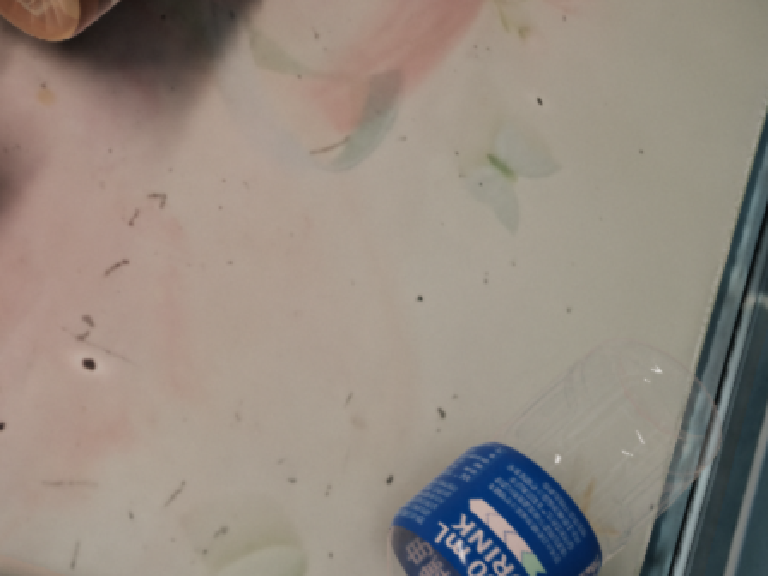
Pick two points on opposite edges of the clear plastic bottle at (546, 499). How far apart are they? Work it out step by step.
True size: about 5.7 cm
Edges: (492, 438), (603, 564)
Size in pixels = sqrt((603 - 492)^2 + (564 - 438)^2) = 168 px
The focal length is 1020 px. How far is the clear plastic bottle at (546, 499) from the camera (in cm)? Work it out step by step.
Depth = focal length * true size / size in pixels = 1020 * 5.7 / 168 = 34.6 cm
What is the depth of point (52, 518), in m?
0.351
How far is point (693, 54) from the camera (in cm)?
46.6
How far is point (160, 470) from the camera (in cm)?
36.5
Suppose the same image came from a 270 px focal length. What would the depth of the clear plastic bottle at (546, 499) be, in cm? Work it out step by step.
Depth = focal length * true size / size in pixels = 270 * 5.7 / 168 = 9.2 cm
